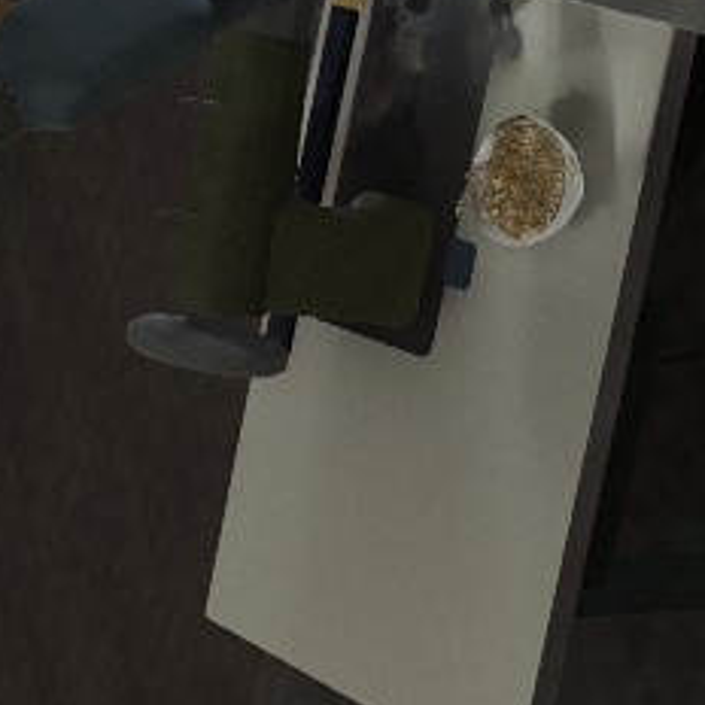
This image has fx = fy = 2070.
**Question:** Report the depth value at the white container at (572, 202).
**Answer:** 178 centimeters

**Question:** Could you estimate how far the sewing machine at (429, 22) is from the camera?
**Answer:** 198 centimeters

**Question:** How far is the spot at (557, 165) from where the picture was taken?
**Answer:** 178 centimeters

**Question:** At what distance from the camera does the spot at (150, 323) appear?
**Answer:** 187 centimeters

